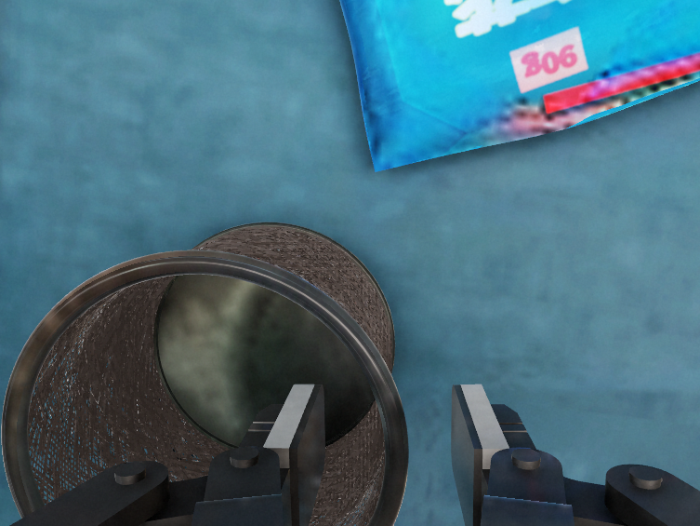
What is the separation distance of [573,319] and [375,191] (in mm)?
81

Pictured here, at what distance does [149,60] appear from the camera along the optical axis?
0.698ft

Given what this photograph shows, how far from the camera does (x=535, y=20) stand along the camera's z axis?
175 millimetres

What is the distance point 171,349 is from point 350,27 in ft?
0.406

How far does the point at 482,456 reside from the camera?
11.8cm

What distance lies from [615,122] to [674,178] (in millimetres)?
27

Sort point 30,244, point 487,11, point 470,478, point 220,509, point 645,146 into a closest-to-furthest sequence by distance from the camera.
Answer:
point 220,509 < point 470,478 < point 487,11 < point 645,146 < point 30,244

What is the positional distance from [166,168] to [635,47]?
152 mm

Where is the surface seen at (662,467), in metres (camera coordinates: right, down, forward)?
(0.112, 0.073, 0.225)

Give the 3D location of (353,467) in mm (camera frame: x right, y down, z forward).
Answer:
(1, 61, 190)

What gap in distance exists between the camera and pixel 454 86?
185mm

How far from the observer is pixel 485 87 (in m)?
0.185

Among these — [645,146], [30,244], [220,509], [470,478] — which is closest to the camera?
[220,509]

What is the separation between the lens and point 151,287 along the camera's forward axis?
192 mm

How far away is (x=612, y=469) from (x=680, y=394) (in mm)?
134

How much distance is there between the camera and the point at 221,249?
16.7 cm

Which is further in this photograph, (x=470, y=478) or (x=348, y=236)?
(x=348, y=236)

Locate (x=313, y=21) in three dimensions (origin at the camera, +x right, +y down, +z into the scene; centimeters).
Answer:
(-1.2, -7.8, 20.7)

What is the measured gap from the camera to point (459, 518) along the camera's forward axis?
233 millimetres

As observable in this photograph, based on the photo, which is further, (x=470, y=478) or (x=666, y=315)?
(x=666, y=315)

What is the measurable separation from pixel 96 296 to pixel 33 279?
0.354ft

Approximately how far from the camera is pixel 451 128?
191 mm

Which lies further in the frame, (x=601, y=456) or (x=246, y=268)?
(x=601, y=456)
